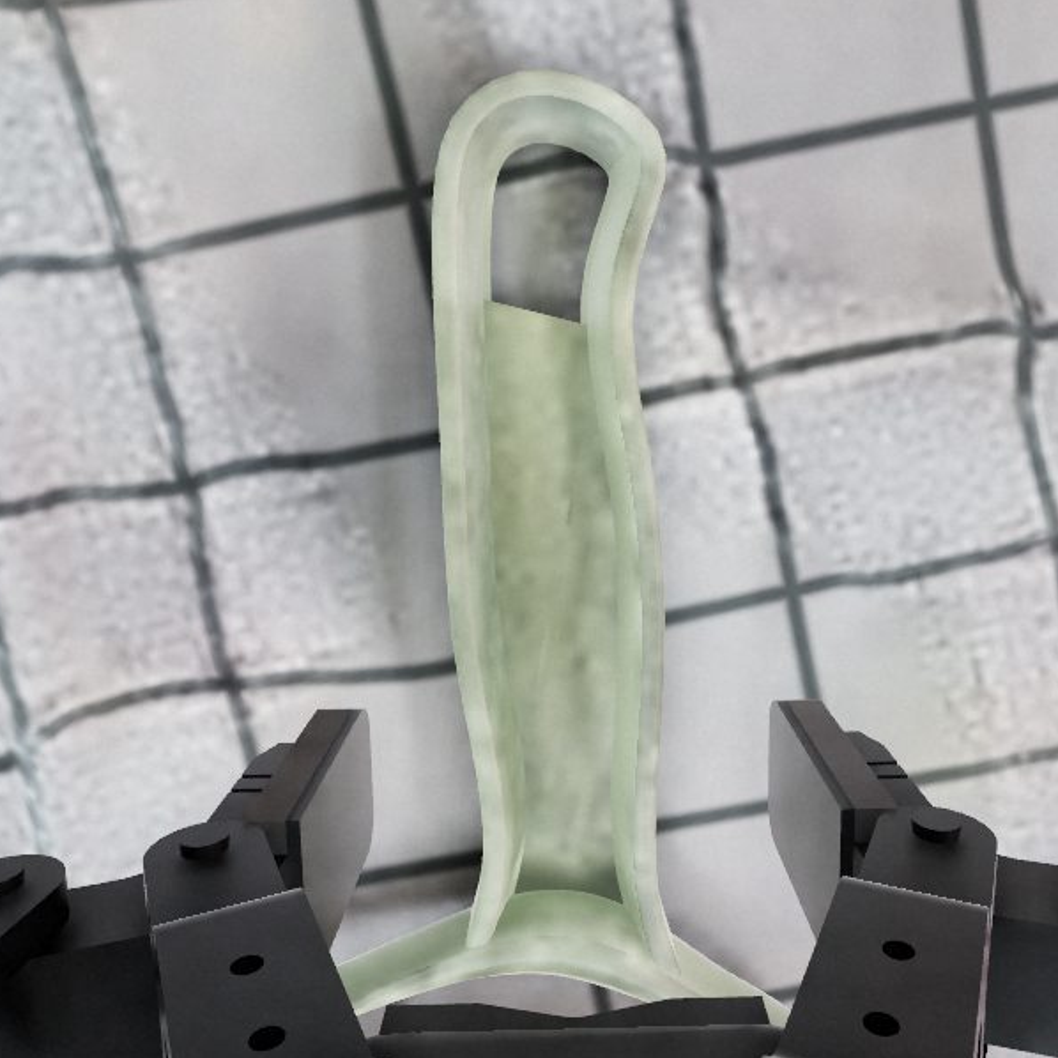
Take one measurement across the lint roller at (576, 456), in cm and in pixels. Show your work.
Real span ≈ 14.0 cm
Edges: (563, 976), (586, 78)
Span in pixels = √((586 − 563)² + (976 − 78)²) = 898 px
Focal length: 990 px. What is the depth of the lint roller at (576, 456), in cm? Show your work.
Distance from the camera = focal length × real span ÷ span in pixels = 990 × 14.0 ÷ 898 = 15.4 cm
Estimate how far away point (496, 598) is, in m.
0.17
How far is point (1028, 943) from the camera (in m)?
0.10
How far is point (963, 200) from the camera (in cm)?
16.4
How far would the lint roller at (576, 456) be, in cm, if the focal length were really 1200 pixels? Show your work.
Distance from the camera = focal length × real span ÷ span in pixels = 1200 × 14.0 ÷ 898 = 18.7 cm
